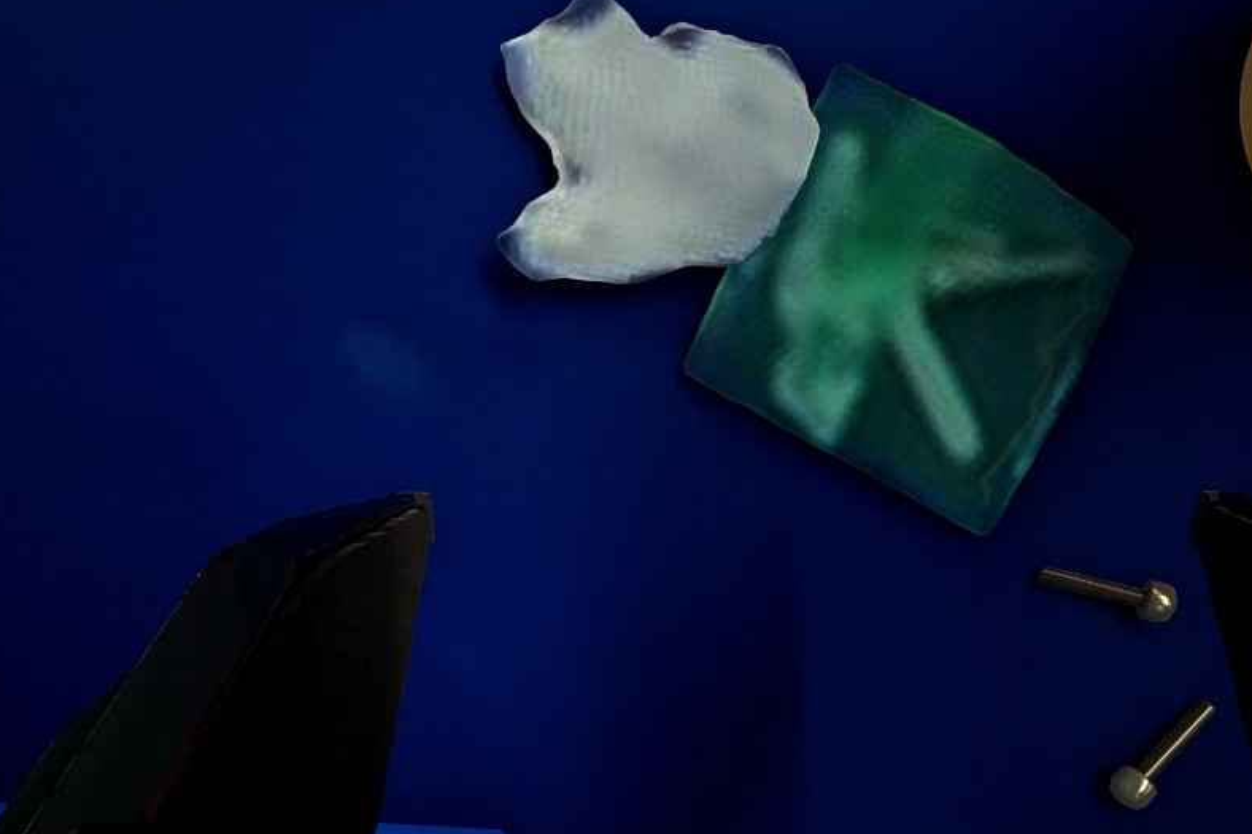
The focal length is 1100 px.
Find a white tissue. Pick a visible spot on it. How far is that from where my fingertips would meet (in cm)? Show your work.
Where the fingertips would meet: at (796, 525), depth ≈ 10.8 cm
White tissue: at (664, 154), depth ≈ 16.8 cm
Ahead = object depth - fingertip depth = 16.8 - 10.8 = 6.0 cm
Right of the fingertips ≈ -1.2 cm
Down from the fingertips ≈ -5.9 cm
Total distance = sqrt(ahead^2 + right^2 + down^2) = sqrt(6.0^2 + (-1.2)^2 + (-5.9)^2) = 8.5 cm
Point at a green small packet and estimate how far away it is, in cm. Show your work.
Location: (839, 316)
Edge pixels: (830, 454), (1000, 144)
Size in the image = sqrt((1000 - 830)^2 + (454 - 144)^2) = 354 px
Real size ≈ 5.6 cm
Distance from the camera = focal length * real size / size in the image = 1100 * 5.6 / 354 = 17.4 cm
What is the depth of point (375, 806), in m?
0.093
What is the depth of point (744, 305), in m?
0.174
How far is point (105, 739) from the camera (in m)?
0.064
